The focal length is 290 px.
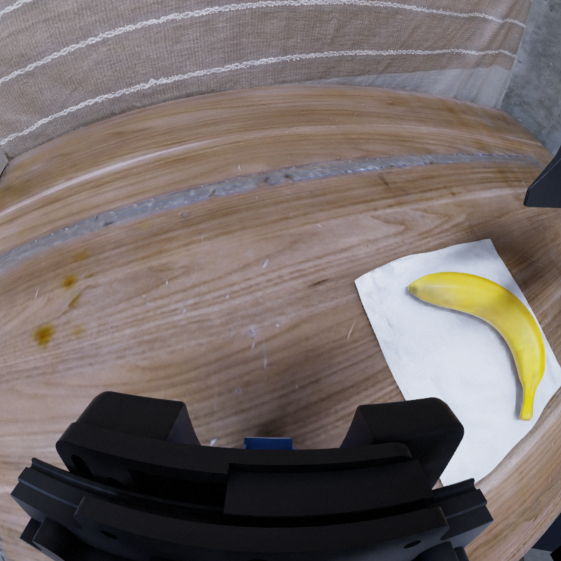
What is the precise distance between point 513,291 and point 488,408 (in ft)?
0.462

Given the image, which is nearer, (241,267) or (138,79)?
(241,267)

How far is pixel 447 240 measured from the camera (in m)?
0.270

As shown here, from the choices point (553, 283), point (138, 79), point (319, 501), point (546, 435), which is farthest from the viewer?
point (138, 79)

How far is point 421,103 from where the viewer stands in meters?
0.479

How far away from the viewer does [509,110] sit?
1.981 ft

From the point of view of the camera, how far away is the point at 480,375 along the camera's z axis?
0.195m

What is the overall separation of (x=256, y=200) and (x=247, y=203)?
10 millimetres

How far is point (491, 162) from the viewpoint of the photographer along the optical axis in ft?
1.267

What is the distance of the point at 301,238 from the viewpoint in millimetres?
254

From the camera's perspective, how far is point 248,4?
28.7 cm

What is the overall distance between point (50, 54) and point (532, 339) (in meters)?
0.669

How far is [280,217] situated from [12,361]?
291mm

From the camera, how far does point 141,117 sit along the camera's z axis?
0.367m

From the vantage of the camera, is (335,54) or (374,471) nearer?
(374,471)

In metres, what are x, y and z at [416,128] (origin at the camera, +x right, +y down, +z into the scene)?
(0.233, -0.257, 0.401)

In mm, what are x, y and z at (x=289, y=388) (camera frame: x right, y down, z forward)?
(6, 74, 187)
